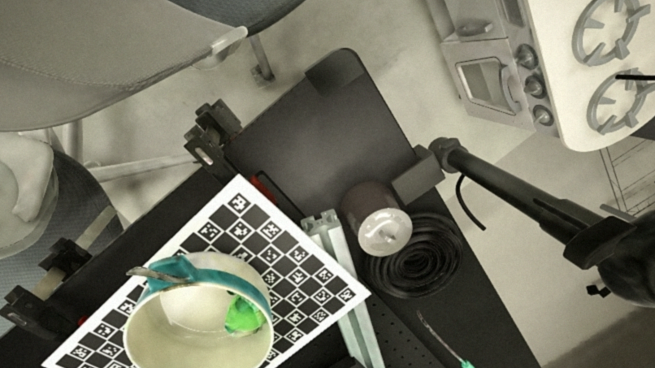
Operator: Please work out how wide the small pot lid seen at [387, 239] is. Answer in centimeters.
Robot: About 5.5 cm.
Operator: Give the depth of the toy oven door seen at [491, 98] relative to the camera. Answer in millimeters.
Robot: About 923 mm.
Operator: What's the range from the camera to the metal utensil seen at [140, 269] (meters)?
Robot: About 0.221 m.
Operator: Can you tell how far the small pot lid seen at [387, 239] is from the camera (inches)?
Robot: About 12.1 in.
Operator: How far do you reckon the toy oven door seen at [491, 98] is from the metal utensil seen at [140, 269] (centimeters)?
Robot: About 101.5 cm.
